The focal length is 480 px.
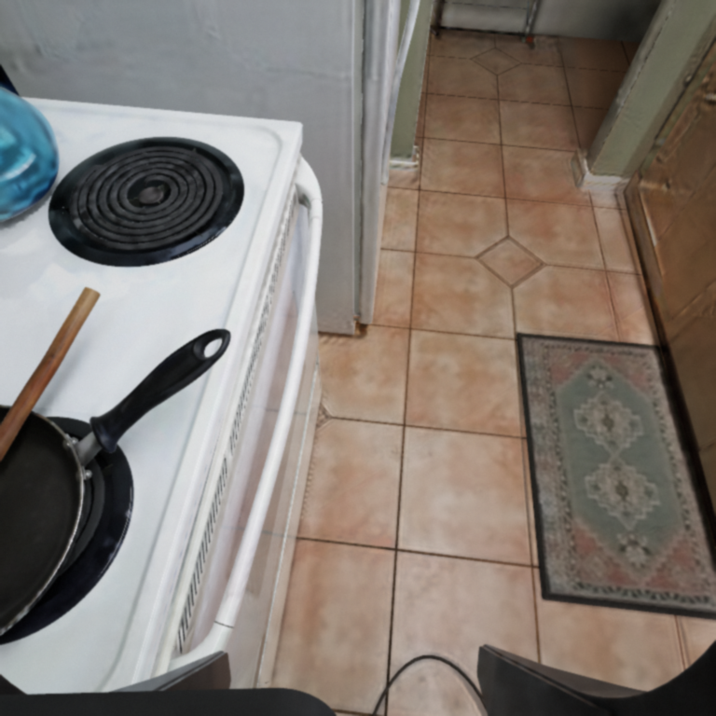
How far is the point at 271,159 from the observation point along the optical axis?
0.676m

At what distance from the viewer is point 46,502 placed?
412mm

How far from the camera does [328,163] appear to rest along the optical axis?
3.360 ft

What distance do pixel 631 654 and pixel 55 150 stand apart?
4.981 feet

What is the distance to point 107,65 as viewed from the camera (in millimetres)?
895

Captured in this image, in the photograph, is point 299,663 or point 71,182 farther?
point 299,663

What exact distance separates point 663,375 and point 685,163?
2.256ft

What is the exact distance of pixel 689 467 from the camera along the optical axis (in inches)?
54.49

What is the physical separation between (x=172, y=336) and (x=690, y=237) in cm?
159.6

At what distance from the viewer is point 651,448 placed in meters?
1.411

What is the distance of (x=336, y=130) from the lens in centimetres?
95.6

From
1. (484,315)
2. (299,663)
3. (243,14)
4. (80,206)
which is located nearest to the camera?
(80,206)

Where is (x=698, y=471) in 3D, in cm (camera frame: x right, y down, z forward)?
(97.2, 32.3, 136.7)

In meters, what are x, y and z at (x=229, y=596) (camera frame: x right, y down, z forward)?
(-0.120, 0.222, 0.447)

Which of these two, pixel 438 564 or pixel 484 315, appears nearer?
pixel 438 564

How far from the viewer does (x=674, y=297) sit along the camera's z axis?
60.15 inches

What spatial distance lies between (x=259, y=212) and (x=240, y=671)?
0.676m
